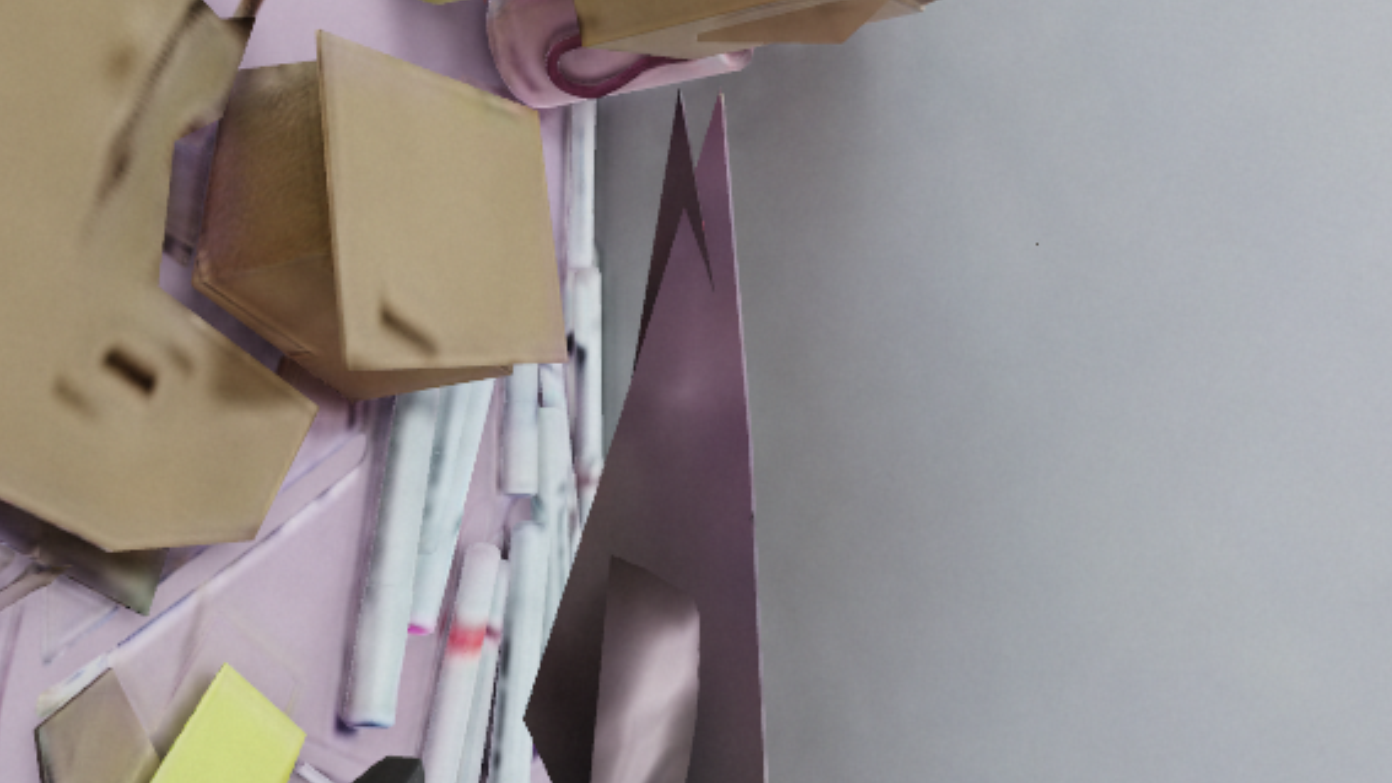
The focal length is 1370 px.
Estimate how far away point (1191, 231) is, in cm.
54.9
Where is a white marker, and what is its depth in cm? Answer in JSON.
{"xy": [475, 420], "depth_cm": 53.6}
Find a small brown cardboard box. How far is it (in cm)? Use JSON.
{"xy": [391, 195], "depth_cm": 41.2}
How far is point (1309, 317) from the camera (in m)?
0.519
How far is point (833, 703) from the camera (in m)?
0.548
